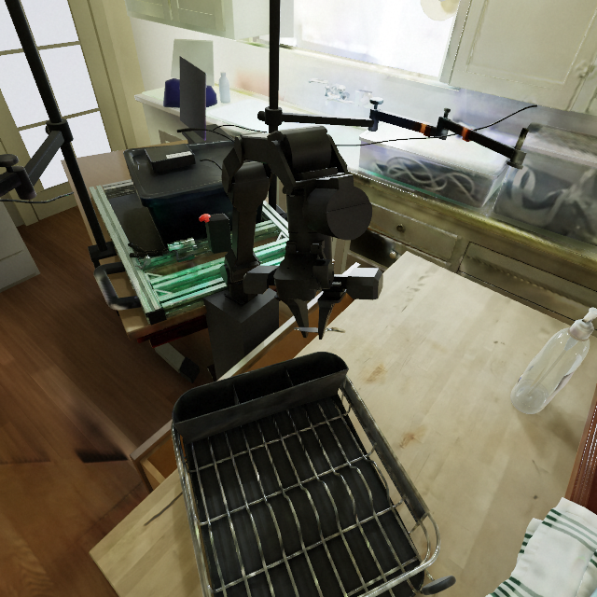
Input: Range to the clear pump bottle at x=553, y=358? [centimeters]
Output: Roughly 70.8cm.
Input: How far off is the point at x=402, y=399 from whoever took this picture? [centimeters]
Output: Roughly 83.0cm.
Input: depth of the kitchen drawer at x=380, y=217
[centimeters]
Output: Roughly 166.4cm.
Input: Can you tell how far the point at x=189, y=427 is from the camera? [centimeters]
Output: Roughly 63.4cm.
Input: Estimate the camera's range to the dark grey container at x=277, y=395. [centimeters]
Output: Roughly 66.3cm.
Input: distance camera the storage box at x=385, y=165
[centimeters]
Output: Roughly 161.4cm.
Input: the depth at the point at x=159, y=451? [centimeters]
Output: Roughly 78.9cm.
